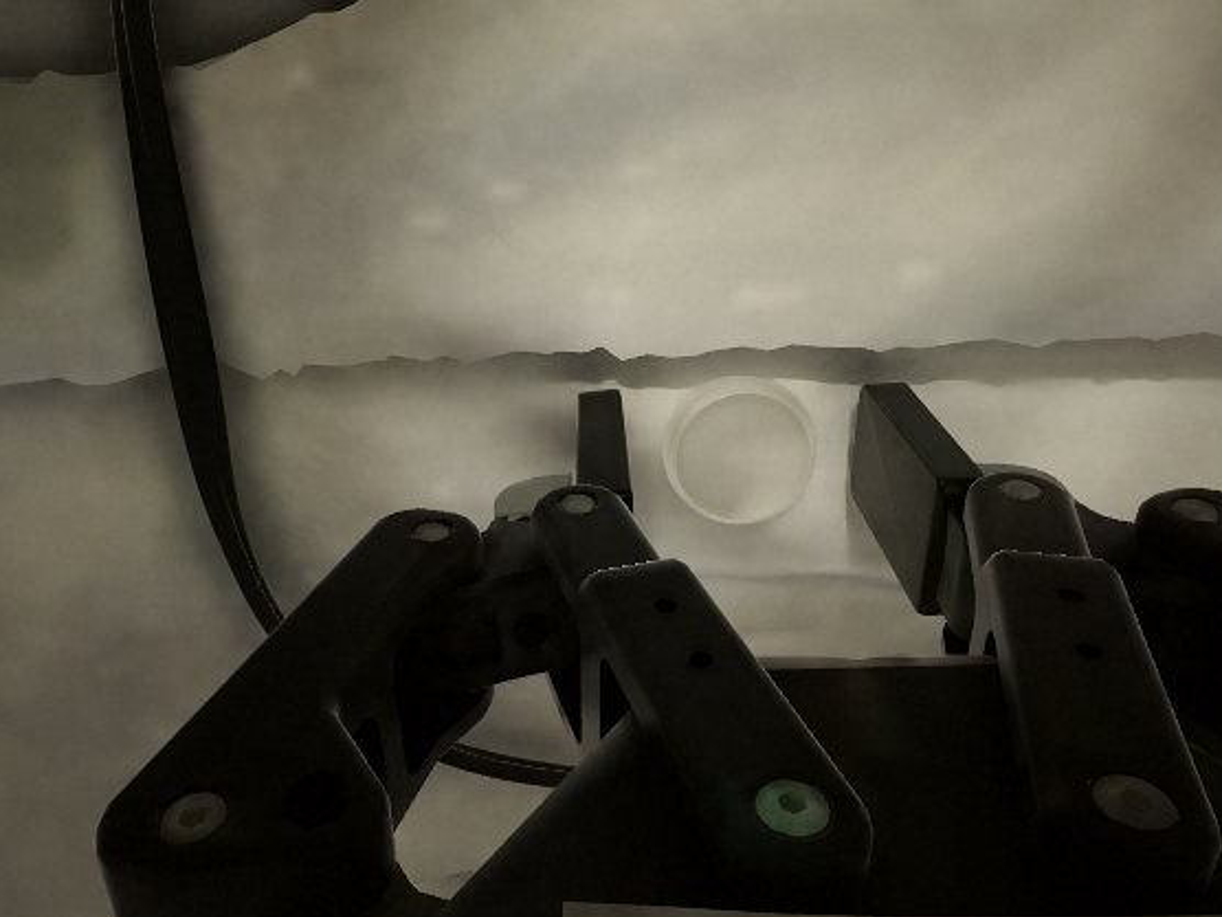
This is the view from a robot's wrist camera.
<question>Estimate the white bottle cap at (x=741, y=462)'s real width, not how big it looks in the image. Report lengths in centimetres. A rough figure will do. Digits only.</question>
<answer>3</answer>
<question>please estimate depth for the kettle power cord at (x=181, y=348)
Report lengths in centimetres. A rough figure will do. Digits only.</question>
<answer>16</answer>
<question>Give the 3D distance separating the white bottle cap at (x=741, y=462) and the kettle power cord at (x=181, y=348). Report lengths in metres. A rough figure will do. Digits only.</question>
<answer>0.10</answer>
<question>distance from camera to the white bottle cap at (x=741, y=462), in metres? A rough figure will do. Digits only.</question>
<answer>0.17</answer>
